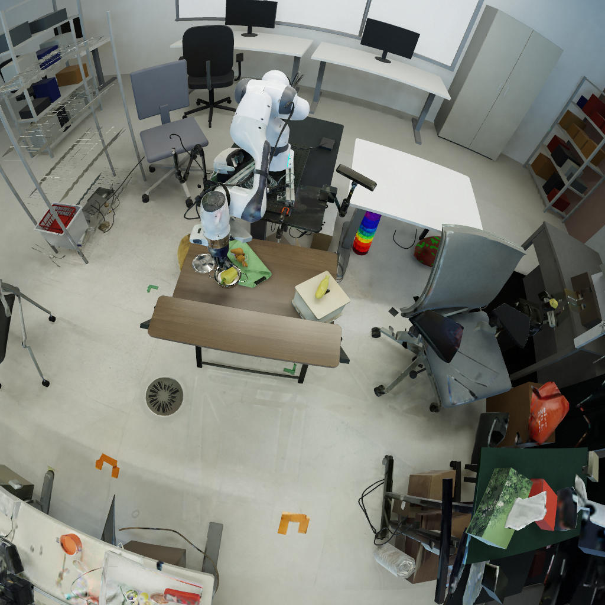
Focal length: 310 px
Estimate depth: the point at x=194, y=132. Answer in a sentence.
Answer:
That's 1.97 metres.
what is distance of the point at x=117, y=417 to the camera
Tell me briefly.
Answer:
About 1.49 metres.
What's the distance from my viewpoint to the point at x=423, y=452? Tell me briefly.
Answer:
About 1.64 metres from the camera.
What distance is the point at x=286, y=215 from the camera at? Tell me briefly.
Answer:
1.38 metres, roughly.
